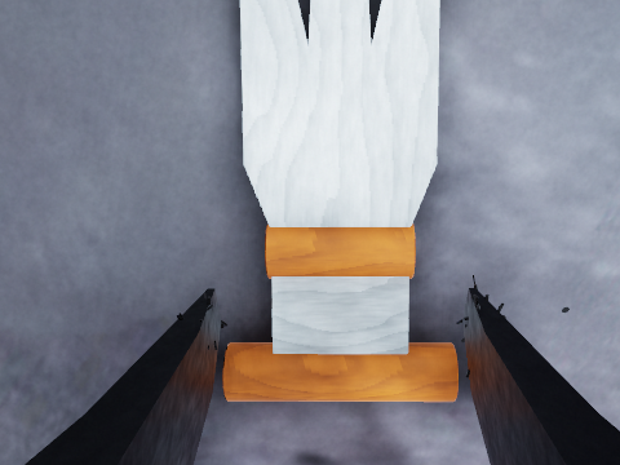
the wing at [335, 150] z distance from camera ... 0.127 metres.
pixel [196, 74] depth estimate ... 0.137 metres.
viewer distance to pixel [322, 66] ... 0.125 metres.
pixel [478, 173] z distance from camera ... 0.136 metres.
